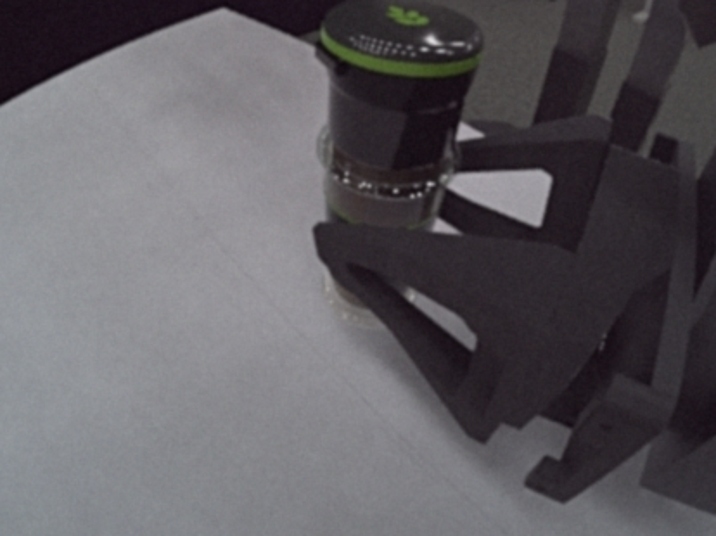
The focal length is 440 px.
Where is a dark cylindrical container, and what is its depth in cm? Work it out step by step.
Position in the image: (400, 172)
Edge pixels: (326, 106), (461, 118)
Size in pixels = √((461 - 326)² + (118 - 106)²) = 136 px
Real size ≈ 3.4 cm
Distance from the camera = focal length × real size / size in pixels = 440 × 3.4 / 136 = 11.0 cm
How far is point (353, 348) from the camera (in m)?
0.199
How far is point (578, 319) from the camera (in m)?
0.071
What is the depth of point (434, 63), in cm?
8.6
